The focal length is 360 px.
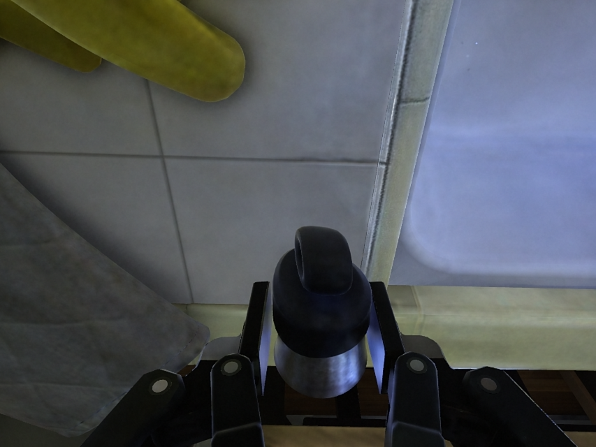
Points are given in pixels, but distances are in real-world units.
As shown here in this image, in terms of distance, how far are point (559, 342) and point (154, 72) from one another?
30.3 cm

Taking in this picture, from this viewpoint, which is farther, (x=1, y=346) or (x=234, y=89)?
(x=1, y=346)

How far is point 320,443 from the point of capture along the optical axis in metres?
0.355

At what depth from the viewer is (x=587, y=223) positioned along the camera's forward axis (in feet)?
0.928

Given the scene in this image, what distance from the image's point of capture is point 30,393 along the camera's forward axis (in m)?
0.234

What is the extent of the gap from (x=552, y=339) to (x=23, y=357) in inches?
13.60

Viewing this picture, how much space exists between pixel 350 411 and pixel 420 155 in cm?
144.0

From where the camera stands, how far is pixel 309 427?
0.367m

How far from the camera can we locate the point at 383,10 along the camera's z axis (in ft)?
0.471

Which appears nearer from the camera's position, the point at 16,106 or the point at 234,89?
the point at 234,89

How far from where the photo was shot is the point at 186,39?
0.123 meters

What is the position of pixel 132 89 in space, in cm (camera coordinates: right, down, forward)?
(-7.4, -6.0, 16.3)

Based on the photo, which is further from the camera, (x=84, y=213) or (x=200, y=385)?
(x=84, y=213)

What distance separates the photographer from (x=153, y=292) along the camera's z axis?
0.213m

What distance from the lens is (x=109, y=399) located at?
22.9 centimetres

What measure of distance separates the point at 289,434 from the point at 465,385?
316 mm

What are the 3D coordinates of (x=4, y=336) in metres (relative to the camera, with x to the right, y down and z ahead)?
(-0.167, 0.064, 0.210)
